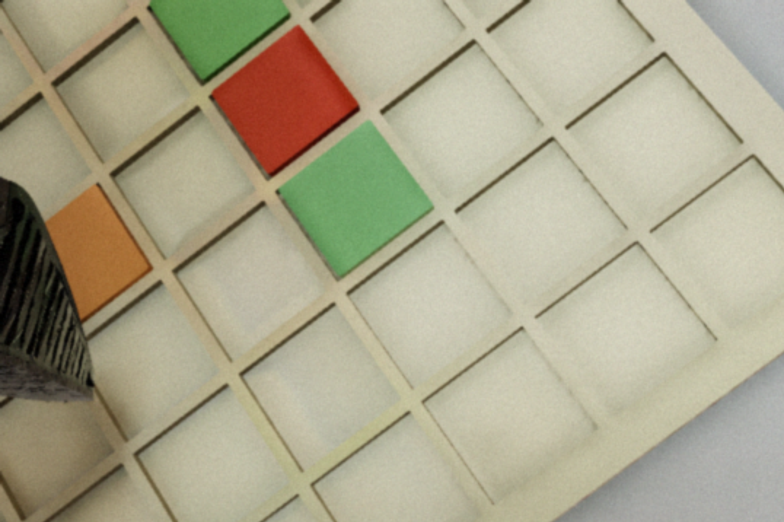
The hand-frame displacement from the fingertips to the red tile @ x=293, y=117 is 1.4 in right, 3.1 in up and 1.1 in forward.
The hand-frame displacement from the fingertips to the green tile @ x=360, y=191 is 2.0 in right, 2.4 in up and 1.0 in forward.
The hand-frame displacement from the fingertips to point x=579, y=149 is 3.8 in right, 2.7 in up and 0.9 in forward.
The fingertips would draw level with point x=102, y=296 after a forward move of 1.2 in.
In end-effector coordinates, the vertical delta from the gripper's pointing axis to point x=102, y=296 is 1.6 in up.
